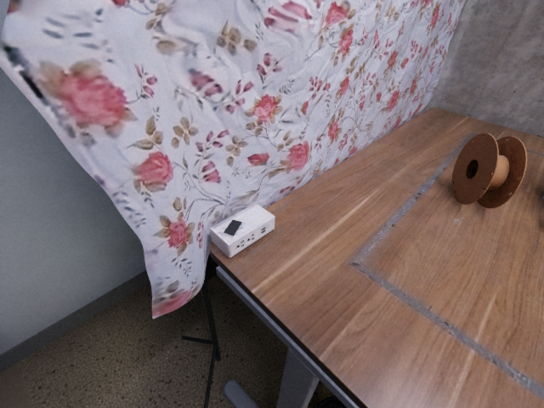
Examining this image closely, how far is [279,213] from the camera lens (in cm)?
71.3

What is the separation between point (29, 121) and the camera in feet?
2.693

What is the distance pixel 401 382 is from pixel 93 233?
1219 mm

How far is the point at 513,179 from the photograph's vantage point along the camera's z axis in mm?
667

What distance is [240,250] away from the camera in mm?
596

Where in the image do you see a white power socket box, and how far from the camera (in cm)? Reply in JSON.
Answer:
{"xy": [236, 226], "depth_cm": 59.9}

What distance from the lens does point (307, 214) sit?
28.17 inches

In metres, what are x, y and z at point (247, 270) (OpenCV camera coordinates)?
(-0.052, 0.142, 0.567)

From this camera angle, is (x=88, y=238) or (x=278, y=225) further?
(x=88, y=238)

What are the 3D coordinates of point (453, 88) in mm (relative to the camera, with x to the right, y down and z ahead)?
(929, -590, 1364)

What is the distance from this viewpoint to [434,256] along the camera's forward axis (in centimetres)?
62.3

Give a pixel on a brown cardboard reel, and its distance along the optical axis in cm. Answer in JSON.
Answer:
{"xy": [484, 166], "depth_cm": 69.2}

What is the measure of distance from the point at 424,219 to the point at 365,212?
159 millimetres

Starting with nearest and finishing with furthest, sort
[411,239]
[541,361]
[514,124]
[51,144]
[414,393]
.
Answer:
1. [414,393]
2. [541,361]
3. [411,239]
4. [51,144]
5. [514,124]

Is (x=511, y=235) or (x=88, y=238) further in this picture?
(x=88, y=238)

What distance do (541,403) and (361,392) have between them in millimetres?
273

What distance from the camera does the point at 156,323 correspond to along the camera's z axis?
132.6 centimetres

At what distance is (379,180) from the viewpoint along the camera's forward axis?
2.825 ft

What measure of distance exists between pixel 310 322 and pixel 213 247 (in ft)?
0.872
